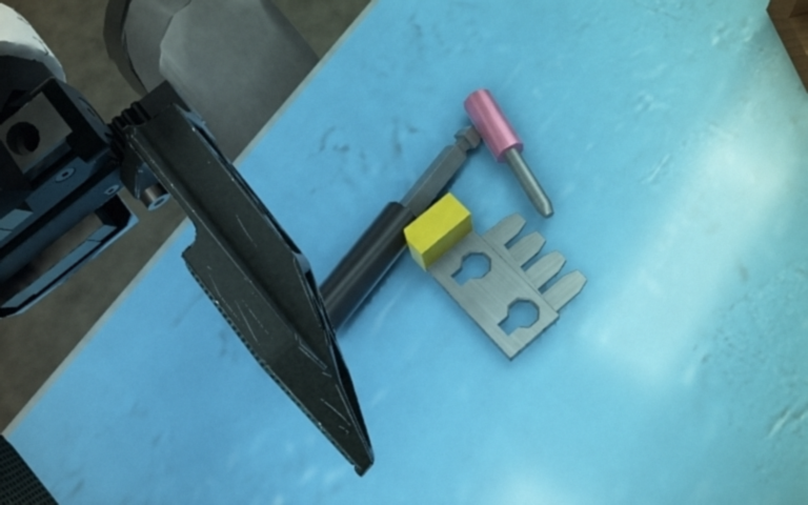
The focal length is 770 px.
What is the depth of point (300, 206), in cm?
29.2
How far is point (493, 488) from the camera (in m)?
0.241
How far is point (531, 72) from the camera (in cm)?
30.1
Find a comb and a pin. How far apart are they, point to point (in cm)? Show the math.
Comb: at (442, 246), depth ≈ 26.5 cm
Pin: at (491, 113), depth ≈ 28.2 cm
Difference across the image ≈ 5.3 cm
Depth difference = 28.2 - 26.5 = 1.7 cm
Straight-line distance = √(difference across the image² + depth difference²) = √(5.3² + 1.7²) = 5.6 cm
